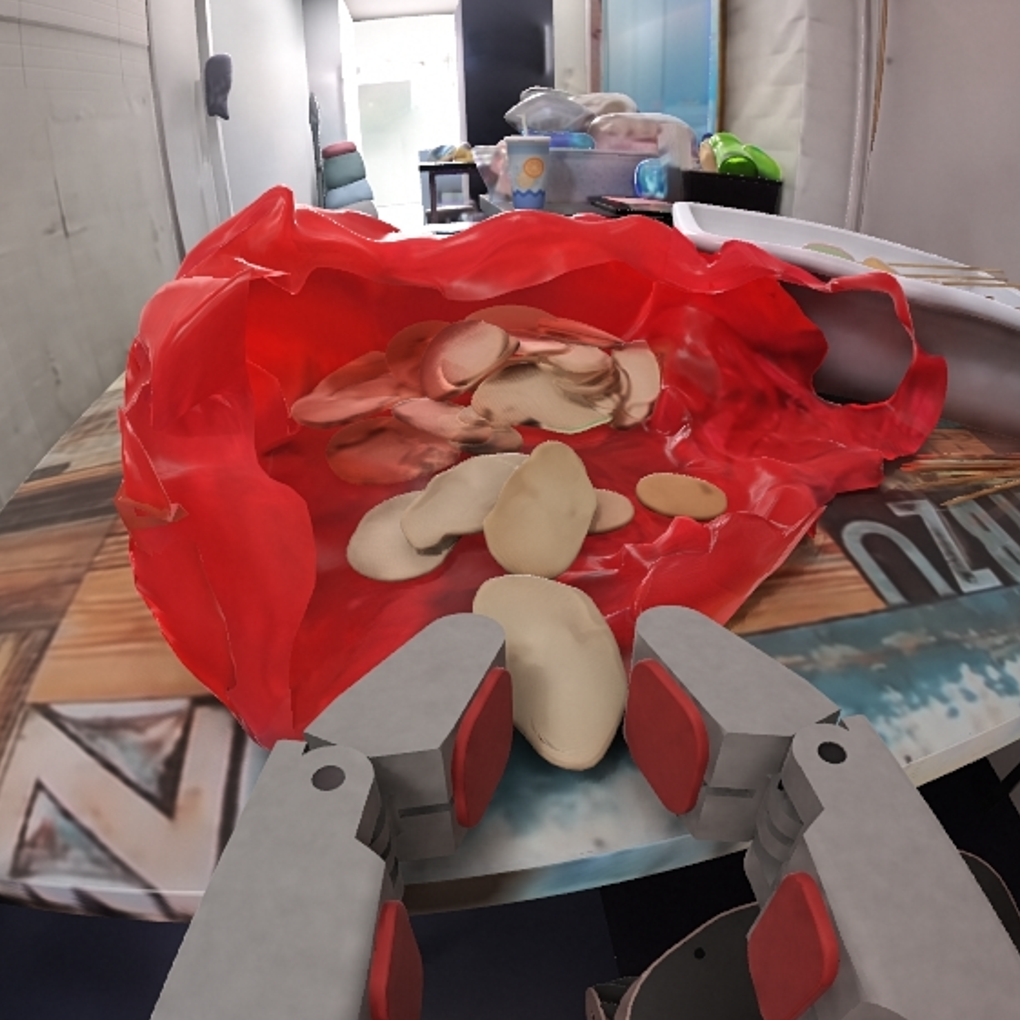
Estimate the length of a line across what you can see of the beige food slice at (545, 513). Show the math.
Real span ≈ 3.5 cm
Edges: (501, 489), (585, 535)
Span in pixels = √((585 - 501)² + (535 - 489)²) = 96 px
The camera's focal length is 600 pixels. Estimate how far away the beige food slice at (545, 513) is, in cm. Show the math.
Depth = focal length × real span / span in pixels = 600 × 3.5 / 96 = 21.9 cm
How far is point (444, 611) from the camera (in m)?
0.197
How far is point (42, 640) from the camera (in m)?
0.189
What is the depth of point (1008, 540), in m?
0.220
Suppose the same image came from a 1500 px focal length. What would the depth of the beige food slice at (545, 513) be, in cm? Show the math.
Depth = focal length × real span / span in pixels = 1500 × 3.5 / 96 = 54.7 cm
